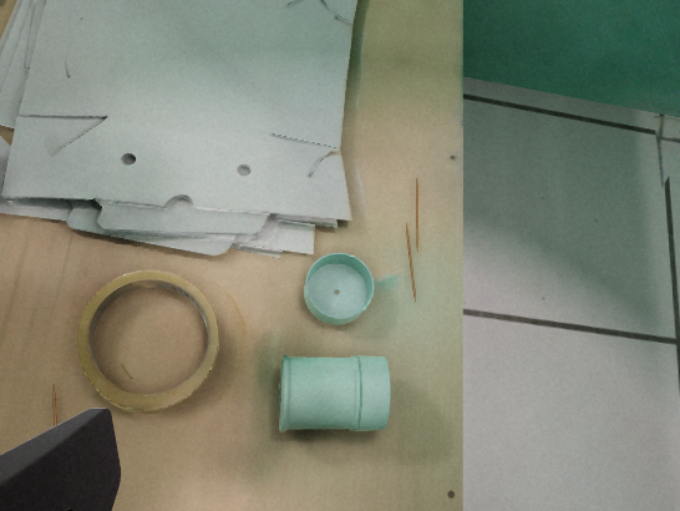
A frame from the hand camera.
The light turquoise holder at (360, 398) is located 369 mm from the end effector's fingertips.
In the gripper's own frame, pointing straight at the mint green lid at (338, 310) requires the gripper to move down.
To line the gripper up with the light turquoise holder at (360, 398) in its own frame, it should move 35 mm left and 222 mm down.
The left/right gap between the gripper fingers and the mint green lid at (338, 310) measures 56 mm left.
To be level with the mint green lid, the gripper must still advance 369 mm.
